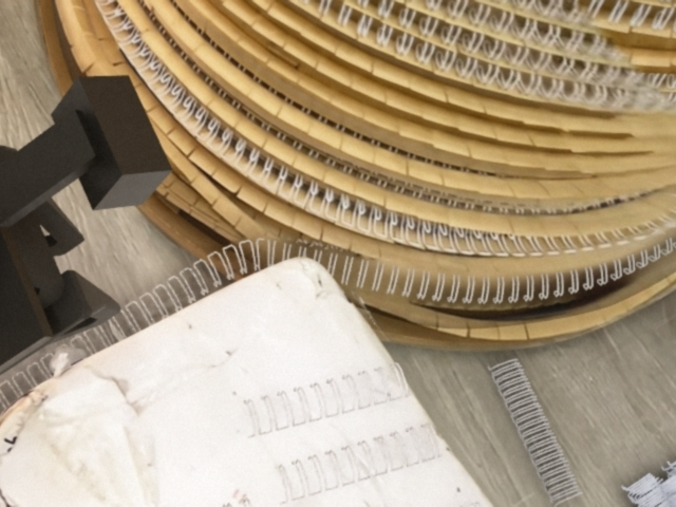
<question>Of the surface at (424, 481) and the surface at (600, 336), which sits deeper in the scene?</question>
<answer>The more distant is the surface at (600, 336).</answer>
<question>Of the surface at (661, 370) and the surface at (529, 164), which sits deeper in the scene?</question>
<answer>The more distant is the surface at (661, 370).</answer>
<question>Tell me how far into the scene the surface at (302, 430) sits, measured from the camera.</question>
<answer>Maybe 596 mm.</answer>
